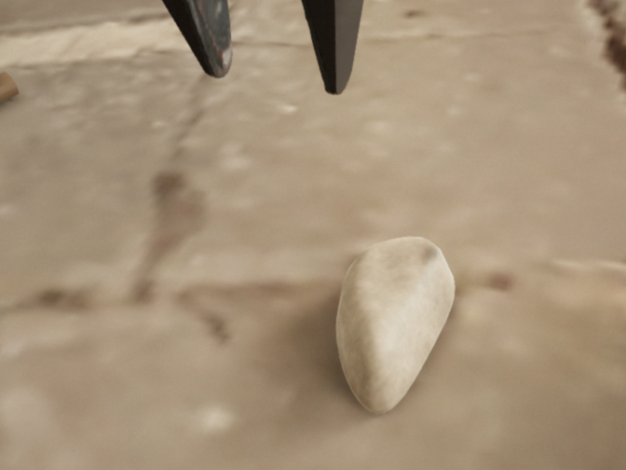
### Distance from pixel (358, 375) to the beige stone seen at (374, 324)? Reply in plain English.
Measured point to point, the beige stone seen at (374, 324) and pixel (358, 375) are 1.3 cm apart.

### Can you see whether pixel (395, 344) or pixel (172, 12) is farther from the camera? Reply in plain English.
Of pixel (395, 344) and pixel (172, 12), the one with the larger depth is pixel (395, 344).

### Determine the distance from pixel (347, 366) to pixel (419, 273). Reply in plain English.
The estimated distance from pixel (419, 273) to pixel (347, 366) is 3.0 cm.

### How far does pixel (347, 366) lie from the point of view of this shot? Reply in plain English.
Pixel (347, 366) sits 25.9 cm from the camera.

